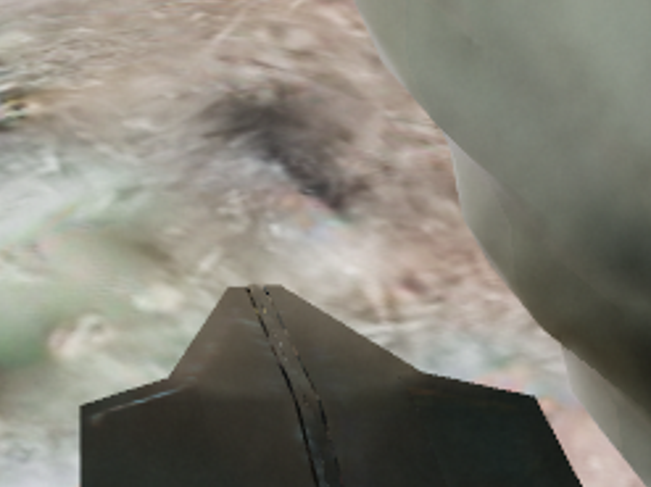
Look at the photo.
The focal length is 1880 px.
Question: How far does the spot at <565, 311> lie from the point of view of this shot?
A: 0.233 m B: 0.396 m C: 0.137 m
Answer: C

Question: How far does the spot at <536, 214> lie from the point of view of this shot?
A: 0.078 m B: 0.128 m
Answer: B

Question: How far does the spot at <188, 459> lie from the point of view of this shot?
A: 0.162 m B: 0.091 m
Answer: B

